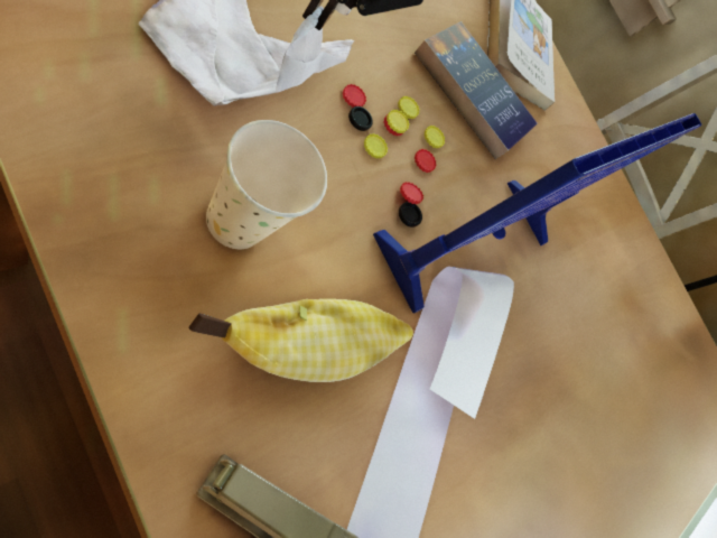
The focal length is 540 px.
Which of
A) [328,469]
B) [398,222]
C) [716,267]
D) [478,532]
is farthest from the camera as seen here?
[716,267]

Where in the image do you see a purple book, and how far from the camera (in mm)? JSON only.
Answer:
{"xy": [492, 117], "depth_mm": 752}

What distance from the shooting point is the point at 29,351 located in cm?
104.1

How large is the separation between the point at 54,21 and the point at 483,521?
0.646 meters

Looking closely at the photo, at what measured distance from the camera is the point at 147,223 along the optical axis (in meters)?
0.481

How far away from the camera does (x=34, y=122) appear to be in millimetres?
460

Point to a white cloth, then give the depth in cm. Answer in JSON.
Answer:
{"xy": [229, 68], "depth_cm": 56.8}

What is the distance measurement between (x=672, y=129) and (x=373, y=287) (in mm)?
349

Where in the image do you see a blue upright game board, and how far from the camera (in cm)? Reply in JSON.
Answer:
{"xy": [494, 223], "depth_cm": 48.9}

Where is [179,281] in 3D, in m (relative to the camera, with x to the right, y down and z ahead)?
(-0.160, 0.012, 0.478)

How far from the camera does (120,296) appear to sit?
1.472 ft

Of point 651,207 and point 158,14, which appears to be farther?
point 651,207

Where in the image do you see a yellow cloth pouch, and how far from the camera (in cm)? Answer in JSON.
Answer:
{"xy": [337, 330], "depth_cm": 48.6}

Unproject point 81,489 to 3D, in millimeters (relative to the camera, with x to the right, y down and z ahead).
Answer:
(-523, 415, 1009)

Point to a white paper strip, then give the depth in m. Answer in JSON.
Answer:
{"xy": [404, 444], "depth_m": 0.537}

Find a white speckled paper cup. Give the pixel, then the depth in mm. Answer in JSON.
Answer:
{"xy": [242, 213], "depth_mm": 441}

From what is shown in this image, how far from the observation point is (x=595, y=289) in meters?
0.787

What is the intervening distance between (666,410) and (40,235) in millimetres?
816

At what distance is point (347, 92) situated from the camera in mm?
658

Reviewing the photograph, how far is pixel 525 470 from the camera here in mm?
607

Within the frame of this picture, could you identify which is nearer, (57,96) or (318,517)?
(318,517)

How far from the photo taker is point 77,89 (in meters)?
0.490

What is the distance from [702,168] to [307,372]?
1.460 metres
